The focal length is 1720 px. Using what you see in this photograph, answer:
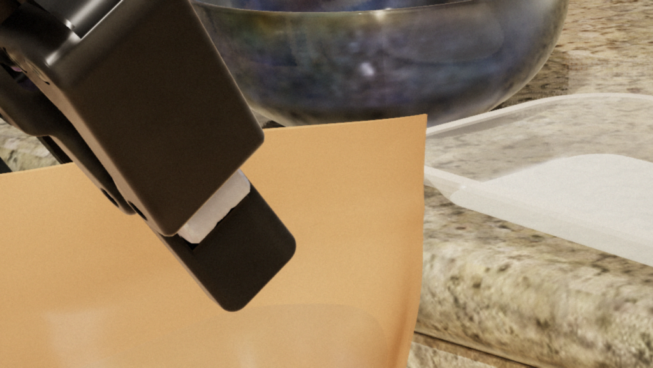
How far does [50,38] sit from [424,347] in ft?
1.31

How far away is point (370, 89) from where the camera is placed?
2.451ft

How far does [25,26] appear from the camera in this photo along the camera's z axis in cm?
28.3

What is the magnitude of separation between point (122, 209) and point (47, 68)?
6.7cm

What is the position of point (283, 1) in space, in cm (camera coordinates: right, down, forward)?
(-2.2, -9.5, 89.4)

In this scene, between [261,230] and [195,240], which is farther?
[261,230]

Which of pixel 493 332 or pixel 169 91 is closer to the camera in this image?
pixel 169 91

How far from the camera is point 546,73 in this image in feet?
2.91

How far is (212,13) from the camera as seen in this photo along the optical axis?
767 mm

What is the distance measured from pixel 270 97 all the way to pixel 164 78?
0.48 m

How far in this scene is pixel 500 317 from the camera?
611 mm

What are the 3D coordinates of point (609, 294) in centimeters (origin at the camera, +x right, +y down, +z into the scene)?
(9.6, 3.7, 58.3)

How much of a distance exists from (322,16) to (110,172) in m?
0.43

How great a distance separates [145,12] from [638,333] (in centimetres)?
32.6

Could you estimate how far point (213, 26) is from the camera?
0.77m

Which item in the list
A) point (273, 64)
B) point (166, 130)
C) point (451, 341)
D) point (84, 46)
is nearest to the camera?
point (84, 46)

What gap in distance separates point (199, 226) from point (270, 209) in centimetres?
2.8

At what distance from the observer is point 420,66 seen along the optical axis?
0.74 metres

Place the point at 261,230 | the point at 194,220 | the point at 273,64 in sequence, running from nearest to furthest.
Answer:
the point at 194,220 < the point at 261,230 < the point at 273,64

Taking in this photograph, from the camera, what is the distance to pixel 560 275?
60.0cm

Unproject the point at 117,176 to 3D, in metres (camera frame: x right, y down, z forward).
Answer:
(-0.037, -0.001, 0.307)

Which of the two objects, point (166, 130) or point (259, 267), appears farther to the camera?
point (259, 267)

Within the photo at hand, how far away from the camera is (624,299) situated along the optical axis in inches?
22.76
